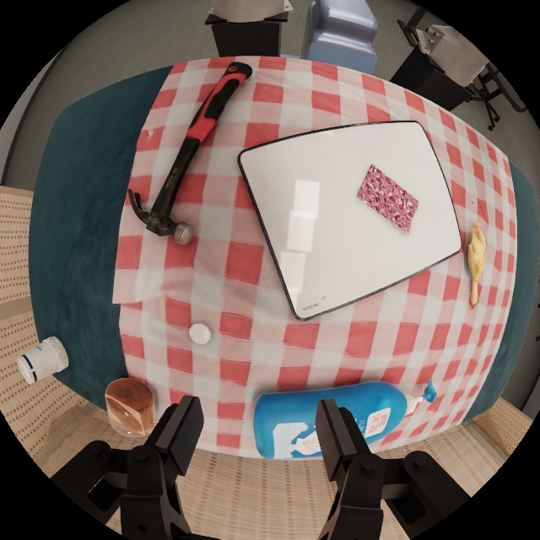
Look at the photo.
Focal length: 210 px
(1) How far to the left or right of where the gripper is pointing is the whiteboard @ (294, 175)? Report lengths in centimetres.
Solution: right by 3.5 cm
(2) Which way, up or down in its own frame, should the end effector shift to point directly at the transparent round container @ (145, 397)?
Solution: down
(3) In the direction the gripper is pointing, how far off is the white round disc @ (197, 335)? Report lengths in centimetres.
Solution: 16.3 cm
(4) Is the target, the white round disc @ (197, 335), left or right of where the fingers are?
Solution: left
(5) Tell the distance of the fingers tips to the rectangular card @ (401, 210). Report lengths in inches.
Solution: 11.0 in
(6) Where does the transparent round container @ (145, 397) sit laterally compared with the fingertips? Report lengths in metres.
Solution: left by 0.183 m
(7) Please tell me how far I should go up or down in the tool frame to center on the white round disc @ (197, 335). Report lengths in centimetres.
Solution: down by 3.0 cm
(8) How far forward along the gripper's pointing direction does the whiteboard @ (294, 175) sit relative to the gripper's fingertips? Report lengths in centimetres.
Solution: 16.7 cm
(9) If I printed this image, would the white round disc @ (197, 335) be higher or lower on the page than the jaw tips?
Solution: higher
